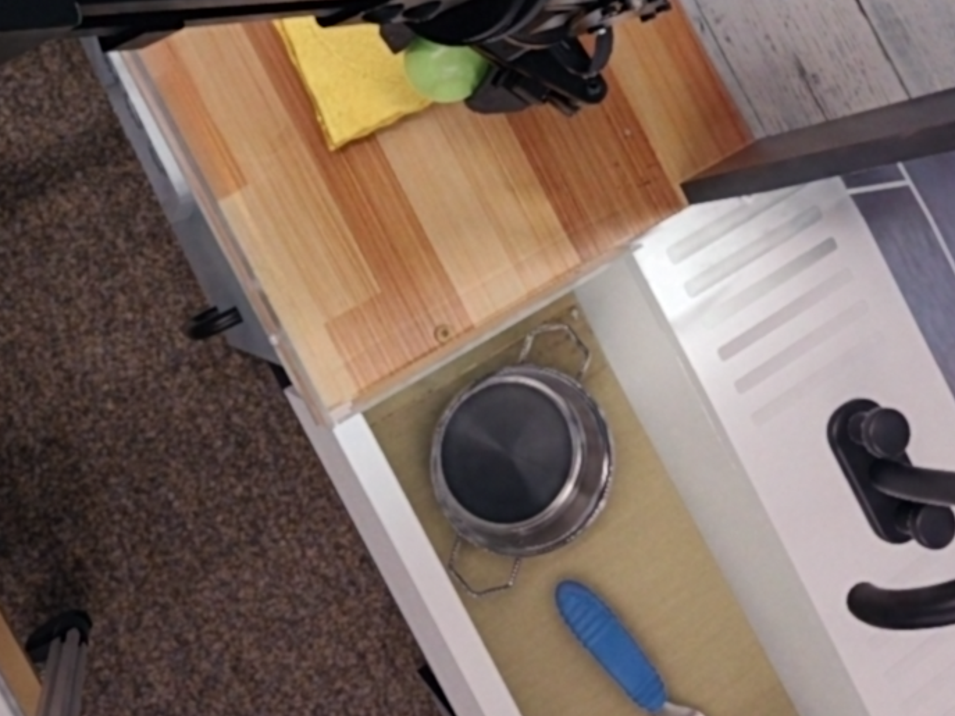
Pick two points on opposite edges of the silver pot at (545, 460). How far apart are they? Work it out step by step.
Real size ≈ 10.0 cm
Edge pixels: (460, 390), (581, 533)
Apparent size = √((581 − 460)² + (533 − 390)²) = 187 px
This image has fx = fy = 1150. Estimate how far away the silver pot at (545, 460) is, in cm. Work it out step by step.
Depth = focal length × real size ÷ apparent size = 1150 × 10.0 ÷ 187 = 61.5 cm
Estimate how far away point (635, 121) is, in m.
0.553
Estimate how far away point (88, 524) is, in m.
0.961
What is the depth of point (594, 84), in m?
0.422
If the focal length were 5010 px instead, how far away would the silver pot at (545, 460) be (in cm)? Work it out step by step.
Depth = focal length × real size ÷ apparent size = 5010 × 10.0 ÷ 187 = 267.9 cm
